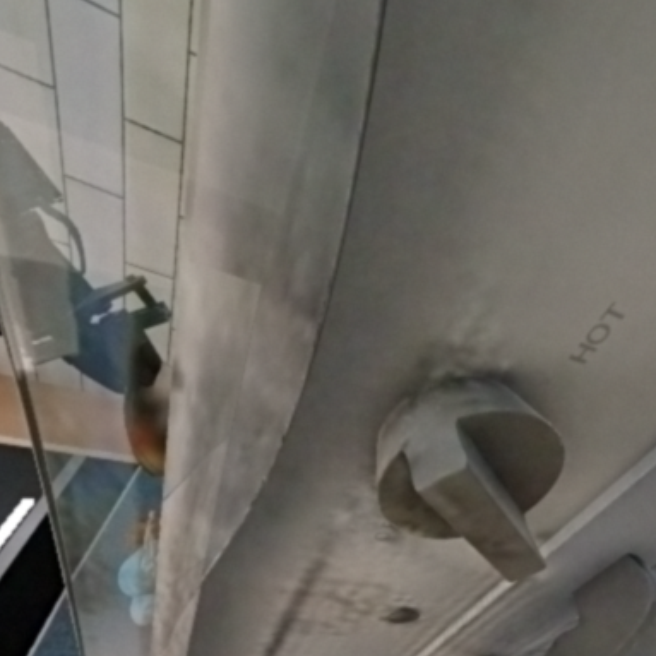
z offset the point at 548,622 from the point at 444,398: 2.1 inches.
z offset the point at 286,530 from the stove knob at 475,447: 1.2 inches.
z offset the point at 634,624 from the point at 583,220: 0.9 inches.
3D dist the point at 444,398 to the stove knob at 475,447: 0.4 inches.
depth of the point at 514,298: 2.5 inches.
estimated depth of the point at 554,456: 2.3 inches.
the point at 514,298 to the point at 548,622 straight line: 6.3 inches.
